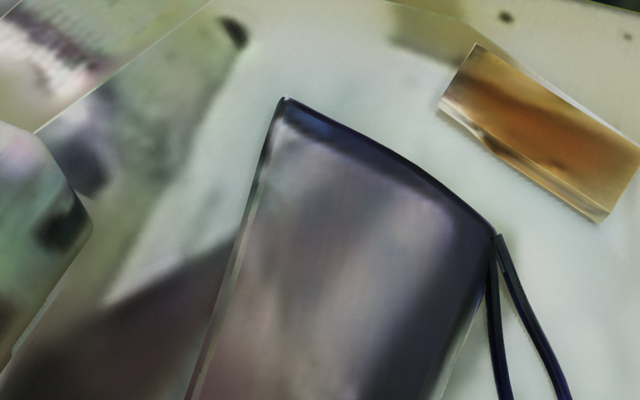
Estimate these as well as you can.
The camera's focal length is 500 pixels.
Relative to the camera, point 70,299 sits at a depth of 15 centimetres.
Relative to the camera, point 22,242 sits at a depth of 13 centimetres.
Relative to the camera, point 275,2 sits at a depth of 22 centimetres.
Relative to the camera, the pouch located at 359,269 sits at a depth of 14 centimetres.
Relative to the camera, point 507,87 sits at a depth of 18 centimetres.
Relative to the camera, point 222,230 sits at a depth of 16 centimetres.
Seen from the camera, point 531,165 lies at a depth of 16 centimetres.
